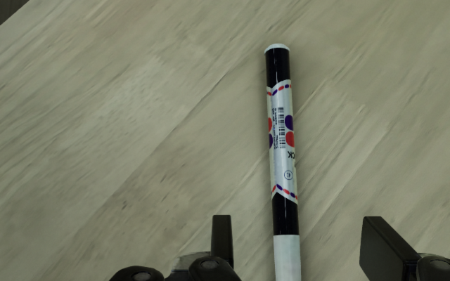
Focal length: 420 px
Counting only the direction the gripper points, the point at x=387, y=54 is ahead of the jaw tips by 126 millimeters.
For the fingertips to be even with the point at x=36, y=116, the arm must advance 105 millimeters.
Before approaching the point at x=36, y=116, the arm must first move 144 millimeters left and 32 millimeters up.
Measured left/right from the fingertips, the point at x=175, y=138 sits 57 millimeters left.
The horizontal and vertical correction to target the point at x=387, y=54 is 81 millimeters right and 69 millimeters up.
